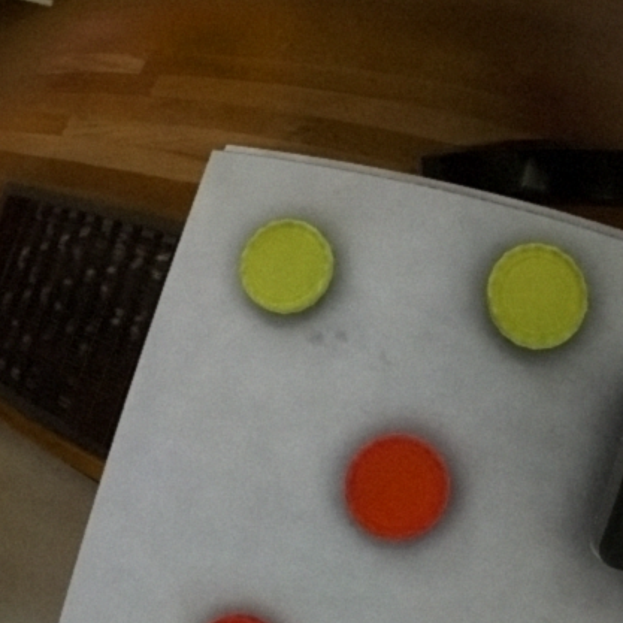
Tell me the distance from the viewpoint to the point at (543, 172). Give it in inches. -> 26.5 inches
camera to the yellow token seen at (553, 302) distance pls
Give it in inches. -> 6.3 inches
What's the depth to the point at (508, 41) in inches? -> 33.5 inches
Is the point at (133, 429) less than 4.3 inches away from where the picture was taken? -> No
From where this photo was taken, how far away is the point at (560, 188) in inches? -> 26.1 inches
